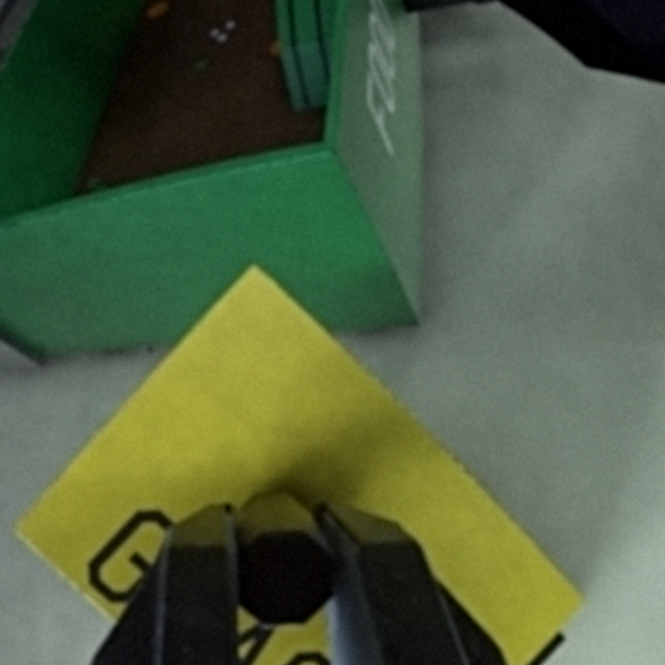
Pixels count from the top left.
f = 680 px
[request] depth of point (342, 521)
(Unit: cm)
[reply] 9.2cm
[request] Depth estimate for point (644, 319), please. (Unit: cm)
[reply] 20.1cm
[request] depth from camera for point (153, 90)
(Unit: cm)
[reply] 30.2cm
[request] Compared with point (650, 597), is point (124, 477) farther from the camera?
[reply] nope
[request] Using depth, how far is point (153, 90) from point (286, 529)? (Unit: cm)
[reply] 27.0cm
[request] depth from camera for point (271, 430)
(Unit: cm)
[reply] 11.4cm
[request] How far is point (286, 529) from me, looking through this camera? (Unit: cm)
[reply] 8.7cm
